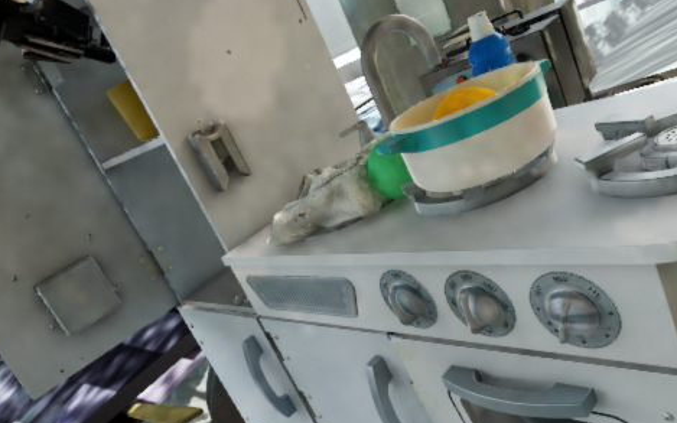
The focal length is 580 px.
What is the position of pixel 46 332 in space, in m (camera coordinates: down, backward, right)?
(0.175, -0.823, -0.419)

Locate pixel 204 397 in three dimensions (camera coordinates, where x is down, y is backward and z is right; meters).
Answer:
(0.690, -2.115, -0.497)

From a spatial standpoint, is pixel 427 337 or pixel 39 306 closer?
pixel 427 337

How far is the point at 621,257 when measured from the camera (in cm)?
32.5

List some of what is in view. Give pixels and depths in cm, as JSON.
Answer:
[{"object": "chair", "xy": [197, 410], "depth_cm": 172.2}, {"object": "crumpled cloth", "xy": [345, 189], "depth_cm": 57.9}, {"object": "cream pot", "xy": [474, 145], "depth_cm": 41.7}]

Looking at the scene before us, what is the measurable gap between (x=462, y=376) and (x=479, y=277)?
0.327ft

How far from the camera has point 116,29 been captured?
642 millimetres

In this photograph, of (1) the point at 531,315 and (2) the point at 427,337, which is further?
(2) the point at 427,337

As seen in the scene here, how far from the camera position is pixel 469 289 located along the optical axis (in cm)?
42.5

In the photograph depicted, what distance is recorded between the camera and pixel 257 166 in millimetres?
740

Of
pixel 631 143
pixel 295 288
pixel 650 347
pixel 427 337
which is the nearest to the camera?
pixel 650 347

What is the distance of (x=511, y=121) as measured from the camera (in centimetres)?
41.4

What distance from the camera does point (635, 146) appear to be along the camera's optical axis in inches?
15.29

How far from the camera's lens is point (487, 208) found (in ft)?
1.52

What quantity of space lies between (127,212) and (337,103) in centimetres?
35.9

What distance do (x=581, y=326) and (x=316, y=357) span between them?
36.6cm

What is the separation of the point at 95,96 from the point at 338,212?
0.49 m

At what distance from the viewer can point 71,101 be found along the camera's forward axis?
841mm
